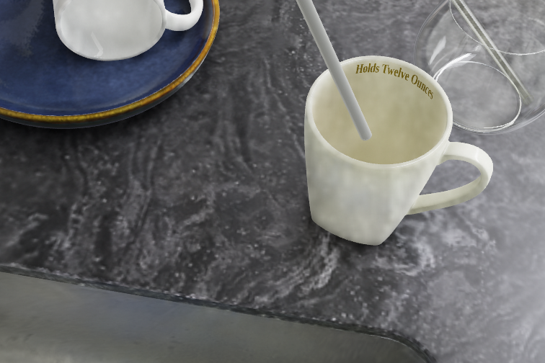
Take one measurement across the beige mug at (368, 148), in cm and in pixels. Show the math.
Physical size ≈ 10.4 cm
Endpoints: (307, 179), (451, 107)
Apparent size = √((451 − 307)² + (179 − 107)²) = 161 px
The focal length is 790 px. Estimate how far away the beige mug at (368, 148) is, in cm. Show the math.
Distance = focal length × physical size ÷ apparent size = 790 × 10.4 ÷ 161 = 51.0 cm
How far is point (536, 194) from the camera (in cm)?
60.7
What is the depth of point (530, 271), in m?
0.564
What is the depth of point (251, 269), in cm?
54.0
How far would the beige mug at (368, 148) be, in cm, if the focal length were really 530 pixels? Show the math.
Distance = focal length × physical size ÷ apparent size = 530 × 10.4 ÷ 161 = 34.2 cm
